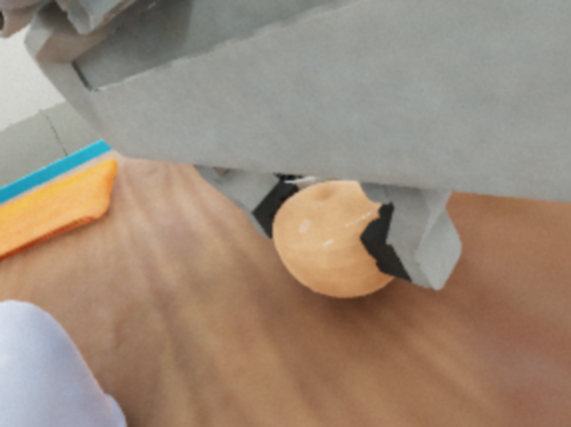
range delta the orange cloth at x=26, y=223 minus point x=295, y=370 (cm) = 16.5
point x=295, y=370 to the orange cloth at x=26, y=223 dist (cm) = 27.7
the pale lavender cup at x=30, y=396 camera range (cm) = 8.8
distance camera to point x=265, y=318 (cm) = 15.1
